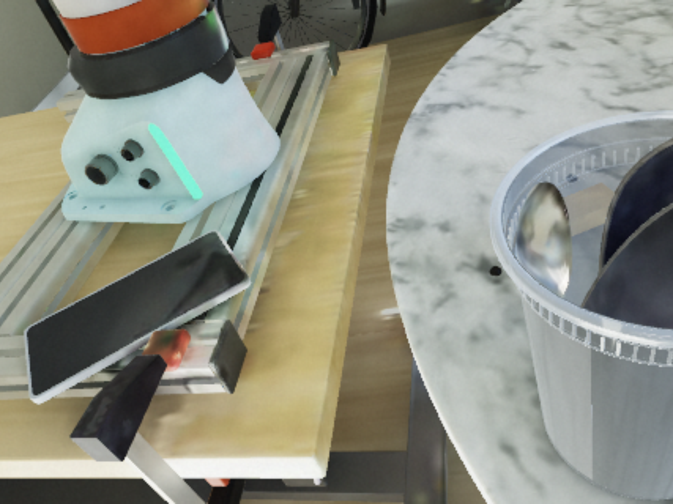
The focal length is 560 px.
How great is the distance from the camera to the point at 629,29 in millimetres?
555

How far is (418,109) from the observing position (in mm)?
544

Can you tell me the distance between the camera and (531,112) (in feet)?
1.601

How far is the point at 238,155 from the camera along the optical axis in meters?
0.503

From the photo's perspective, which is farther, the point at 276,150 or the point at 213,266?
the point at 276,150

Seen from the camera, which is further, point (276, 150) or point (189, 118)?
point (276, 150)

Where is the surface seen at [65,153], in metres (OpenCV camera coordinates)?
(-0.247, -0.090, 0.517)

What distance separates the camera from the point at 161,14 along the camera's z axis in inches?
16.65

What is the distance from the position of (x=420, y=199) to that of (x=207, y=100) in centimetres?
19.8

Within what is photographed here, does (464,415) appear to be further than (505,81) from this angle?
No

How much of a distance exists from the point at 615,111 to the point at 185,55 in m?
0.355

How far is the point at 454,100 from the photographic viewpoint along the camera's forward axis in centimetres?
54.0

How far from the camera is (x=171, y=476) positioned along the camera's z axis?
359 mm

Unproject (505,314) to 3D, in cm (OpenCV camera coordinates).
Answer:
(10.2, 3.8, 33.3)

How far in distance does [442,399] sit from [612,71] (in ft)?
1.229

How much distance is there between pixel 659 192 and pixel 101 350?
0.347 metres

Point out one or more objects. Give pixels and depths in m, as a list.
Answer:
- spoon (546, 233): 0.162 m
- phone (51, 358): 0.393 m

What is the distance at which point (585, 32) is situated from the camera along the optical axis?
22.60 inches
